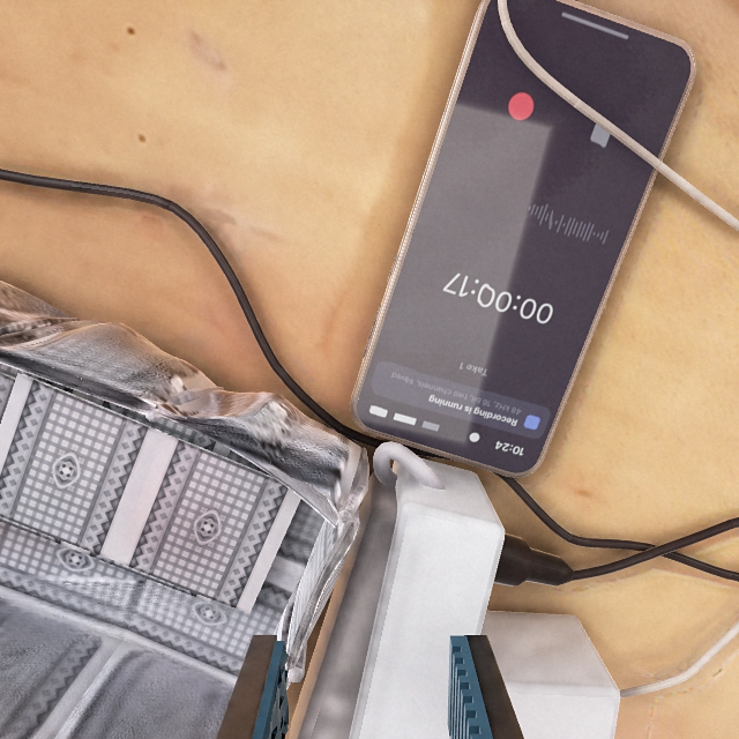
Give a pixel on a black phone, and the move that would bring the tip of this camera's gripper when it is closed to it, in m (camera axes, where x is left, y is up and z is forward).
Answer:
(504, 185), offset (-0.048, 0.141, 0.067)

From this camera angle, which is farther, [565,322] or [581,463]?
[581,463]

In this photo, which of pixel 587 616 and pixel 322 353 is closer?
pixel 322 353

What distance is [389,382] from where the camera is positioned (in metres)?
0.225

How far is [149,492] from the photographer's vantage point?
0.754ft

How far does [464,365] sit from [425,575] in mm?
77

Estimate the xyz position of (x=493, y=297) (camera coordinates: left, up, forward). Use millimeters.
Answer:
(-46, 26, 219)

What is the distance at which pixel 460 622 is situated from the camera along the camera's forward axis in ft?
0.648

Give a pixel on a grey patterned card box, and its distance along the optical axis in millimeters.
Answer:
[49, 448], 226 millimeters

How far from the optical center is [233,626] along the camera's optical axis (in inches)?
9.80

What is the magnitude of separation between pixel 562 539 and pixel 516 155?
154 mm

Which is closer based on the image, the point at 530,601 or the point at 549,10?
the point at 549,10

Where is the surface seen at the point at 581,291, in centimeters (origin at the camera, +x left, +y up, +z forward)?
(-7.8, 2.9, 21.9)

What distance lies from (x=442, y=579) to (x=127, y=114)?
7.75 inches

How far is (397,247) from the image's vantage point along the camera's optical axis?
22.6 centimetres

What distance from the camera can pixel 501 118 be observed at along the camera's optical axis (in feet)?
0.681

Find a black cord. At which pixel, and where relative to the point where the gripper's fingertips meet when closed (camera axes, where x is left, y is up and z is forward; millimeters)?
(544, 569), offset (-69, -3, 90)

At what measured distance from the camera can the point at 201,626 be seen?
0.817ft

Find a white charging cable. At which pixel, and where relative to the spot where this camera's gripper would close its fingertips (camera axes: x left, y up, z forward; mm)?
(707, 203), offset (-120, 134, 68)

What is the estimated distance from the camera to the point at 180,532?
0.763 feet

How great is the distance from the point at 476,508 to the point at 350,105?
0.149 m
